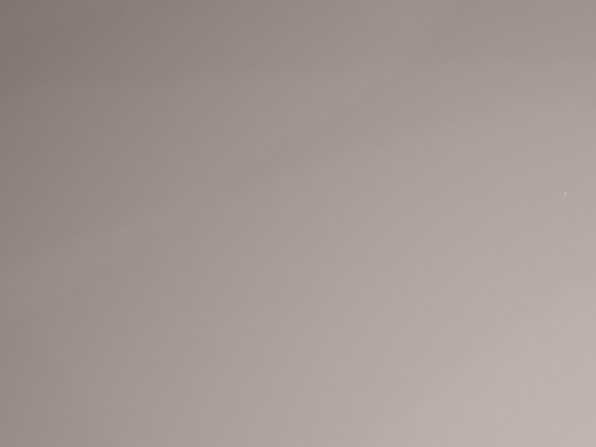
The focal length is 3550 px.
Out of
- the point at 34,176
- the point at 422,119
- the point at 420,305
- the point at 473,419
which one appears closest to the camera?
the point at 34,176

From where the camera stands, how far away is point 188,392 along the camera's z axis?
1925mm

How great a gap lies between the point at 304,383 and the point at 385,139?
18.2 centimetres

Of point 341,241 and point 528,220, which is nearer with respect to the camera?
point 341,241

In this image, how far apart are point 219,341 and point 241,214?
0.318 feet

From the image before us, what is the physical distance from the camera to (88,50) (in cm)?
165.3

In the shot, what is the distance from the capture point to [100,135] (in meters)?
1.71

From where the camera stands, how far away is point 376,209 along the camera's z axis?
194.3cm

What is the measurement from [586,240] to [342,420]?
19.7 centimetres

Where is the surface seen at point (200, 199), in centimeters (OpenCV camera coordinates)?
(-5.0, -1.2, 180.7)

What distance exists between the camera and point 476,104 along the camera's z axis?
1946 mm

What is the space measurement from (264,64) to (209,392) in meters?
0.25

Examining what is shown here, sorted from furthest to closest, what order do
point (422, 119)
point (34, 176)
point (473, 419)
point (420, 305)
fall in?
point (473, 419) → point (420, 305) → point (422, 119) → point (34, 176)

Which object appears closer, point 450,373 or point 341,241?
point 341,241

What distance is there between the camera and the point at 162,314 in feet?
6.08

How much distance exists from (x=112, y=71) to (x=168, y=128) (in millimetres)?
74

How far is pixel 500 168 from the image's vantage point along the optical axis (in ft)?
6.60

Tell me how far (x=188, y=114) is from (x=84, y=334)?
0.14 meters

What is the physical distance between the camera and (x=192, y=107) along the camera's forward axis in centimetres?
174.7

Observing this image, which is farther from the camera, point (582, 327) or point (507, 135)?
point (582, 327)

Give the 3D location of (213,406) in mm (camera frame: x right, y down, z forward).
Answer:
(-47, 101, 1955)

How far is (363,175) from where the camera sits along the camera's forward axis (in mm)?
1909

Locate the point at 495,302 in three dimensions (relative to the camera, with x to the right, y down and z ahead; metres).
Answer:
(0.118, 0.047, 2.118)
